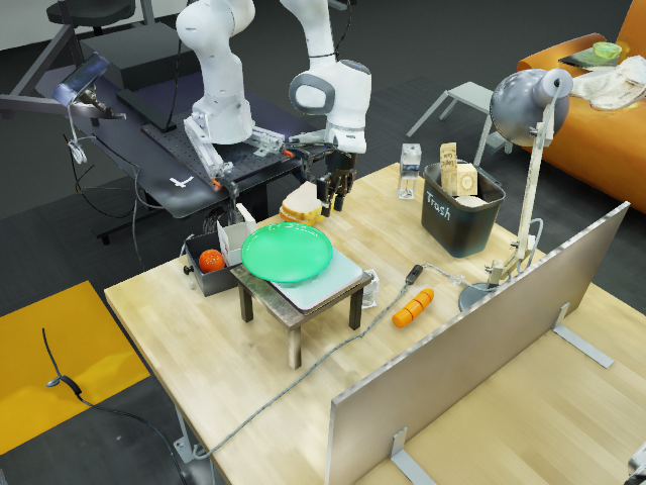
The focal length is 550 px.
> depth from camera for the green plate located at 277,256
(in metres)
Roughly 1.07 metres.
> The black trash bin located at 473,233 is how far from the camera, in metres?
That's 1.29 metres.
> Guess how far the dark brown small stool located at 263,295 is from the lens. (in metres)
Around 1.04 metres.
